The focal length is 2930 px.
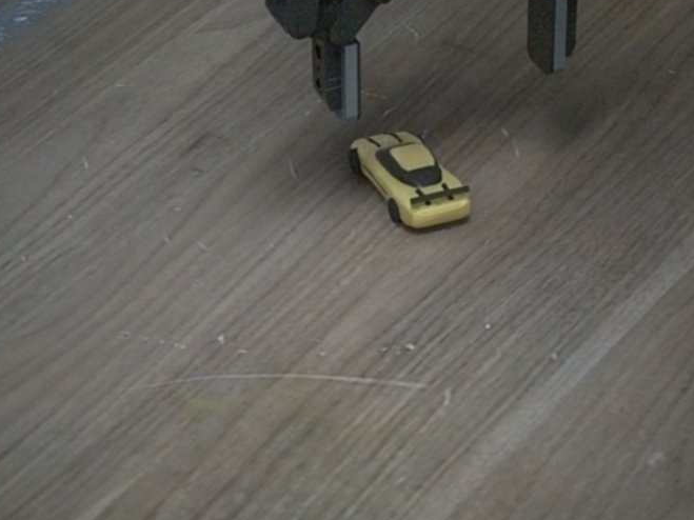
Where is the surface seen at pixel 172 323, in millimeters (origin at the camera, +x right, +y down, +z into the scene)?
(-69, 25, 1156)

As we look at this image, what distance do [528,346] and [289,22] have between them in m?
0.158

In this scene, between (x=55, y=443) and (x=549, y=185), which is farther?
(x=549, y=185)

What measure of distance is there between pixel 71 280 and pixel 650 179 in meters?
0.253

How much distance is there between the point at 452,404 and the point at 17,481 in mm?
168

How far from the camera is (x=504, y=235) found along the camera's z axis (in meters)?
1.210

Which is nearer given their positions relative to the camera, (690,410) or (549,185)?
(690,410)

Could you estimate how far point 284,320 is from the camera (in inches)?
45.60

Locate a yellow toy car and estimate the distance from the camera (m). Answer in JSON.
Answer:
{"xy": [397, 156], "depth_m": 1.222}

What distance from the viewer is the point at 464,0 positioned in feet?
4.522

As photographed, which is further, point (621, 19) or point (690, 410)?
point (621, 19)

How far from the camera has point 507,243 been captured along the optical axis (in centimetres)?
120.5

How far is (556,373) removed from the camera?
1.130 m

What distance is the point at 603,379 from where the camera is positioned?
3.695 feet

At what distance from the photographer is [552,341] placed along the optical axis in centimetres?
114.7

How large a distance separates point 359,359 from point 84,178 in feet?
0.576

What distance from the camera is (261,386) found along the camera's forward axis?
3.679 ft

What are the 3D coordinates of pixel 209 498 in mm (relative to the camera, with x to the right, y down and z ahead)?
(-50, 87, 1064)
